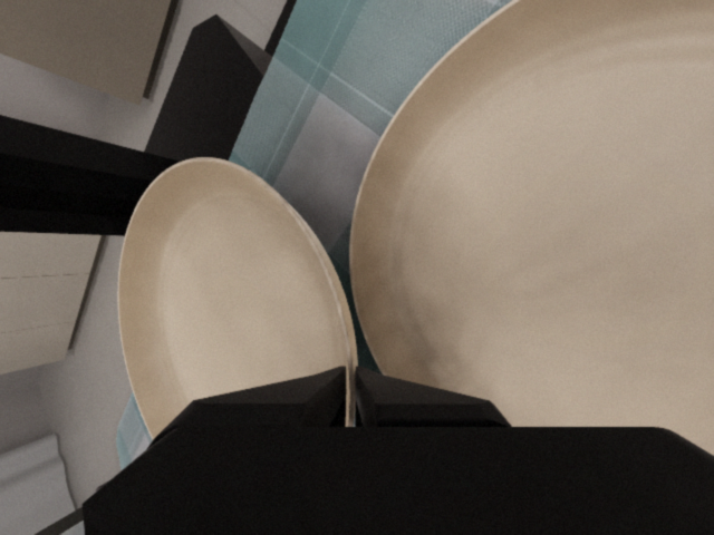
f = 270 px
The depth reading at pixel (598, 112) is 4.3 in.
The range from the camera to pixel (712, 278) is 3.8 in.
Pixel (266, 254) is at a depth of 6.0 in.
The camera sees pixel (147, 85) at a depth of 46.7 in.
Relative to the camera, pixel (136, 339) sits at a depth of 8.1 in.
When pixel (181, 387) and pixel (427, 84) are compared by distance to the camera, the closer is pixel (427, 84).
